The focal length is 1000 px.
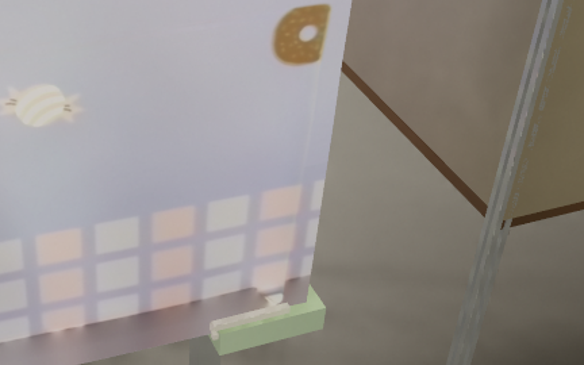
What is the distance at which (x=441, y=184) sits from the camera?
9.739 feet

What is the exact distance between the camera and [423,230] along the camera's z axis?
2785mm

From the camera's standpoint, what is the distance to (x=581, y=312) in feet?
8.43

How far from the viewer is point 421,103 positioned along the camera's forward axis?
1765 mm

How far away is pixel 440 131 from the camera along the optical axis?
68.03 inches

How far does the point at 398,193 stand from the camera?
291.3cm

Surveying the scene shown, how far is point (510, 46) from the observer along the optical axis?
4.971 ft

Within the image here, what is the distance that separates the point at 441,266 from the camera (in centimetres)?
266.5
